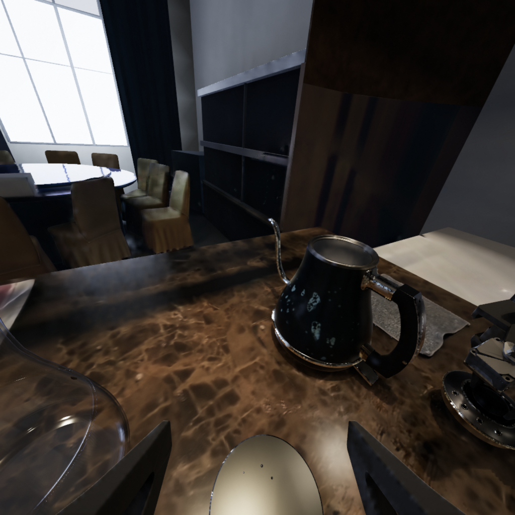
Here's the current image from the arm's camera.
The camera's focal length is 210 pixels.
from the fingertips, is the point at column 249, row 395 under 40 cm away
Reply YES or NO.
YES

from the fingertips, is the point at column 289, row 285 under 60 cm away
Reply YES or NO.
YES

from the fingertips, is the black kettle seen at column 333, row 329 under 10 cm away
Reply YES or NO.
NO

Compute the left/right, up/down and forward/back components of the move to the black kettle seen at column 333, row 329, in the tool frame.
right: 9.7 cm; down: 4.8 cm; forward: 17.4 cm

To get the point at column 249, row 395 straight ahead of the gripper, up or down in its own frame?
down

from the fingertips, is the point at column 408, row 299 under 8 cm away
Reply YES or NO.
NO

